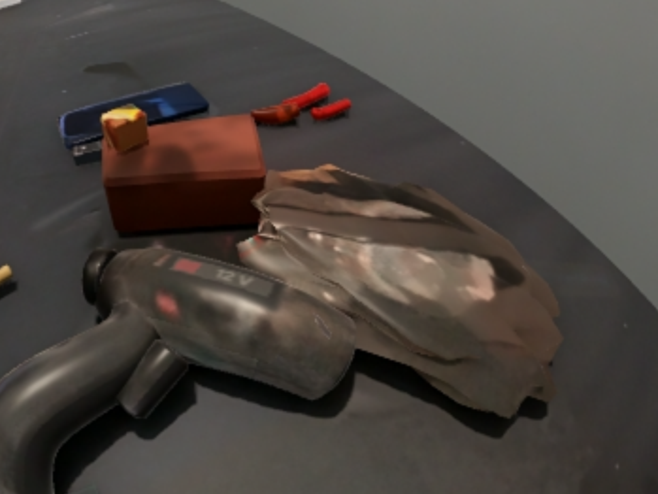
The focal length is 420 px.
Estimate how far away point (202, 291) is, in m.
0.203
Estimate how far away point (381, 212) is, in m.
0.276
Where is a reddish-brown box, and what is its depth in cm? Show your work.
Location: (185, 163)
Endpoints: (102, 178), (265, 167)
Span in pixels = √((265 − 102)² + (178 − 167)²) = 163 px
Actual span ≈ 11.0 cm
Depth = focal length × actual span ÷ span in pixels = 420 × 11.0 ÷ 163 = 28.3 cm
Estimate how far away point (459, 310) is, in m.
0.231
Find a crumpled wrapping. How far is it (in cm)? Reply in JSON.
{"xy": [349, 225], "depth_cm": 26.3}
